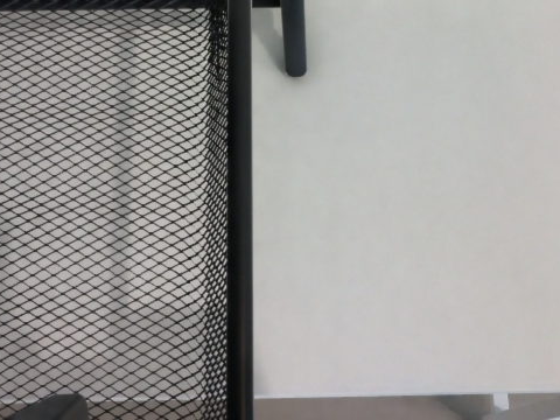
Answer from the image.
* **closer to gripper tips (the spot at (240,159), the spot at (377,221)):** The spot at (240,159).
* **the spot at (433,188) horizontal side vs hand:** Right.
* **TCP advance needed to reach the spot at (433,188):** 24.1cm.
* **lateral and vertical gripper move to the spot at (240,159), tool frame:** 3.3cm to the left and 1.6cm up.
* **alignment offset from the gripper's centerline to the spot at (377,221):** 1.0cm to the right and 3.9cm down.
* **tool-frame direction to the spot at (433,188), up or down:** Down.
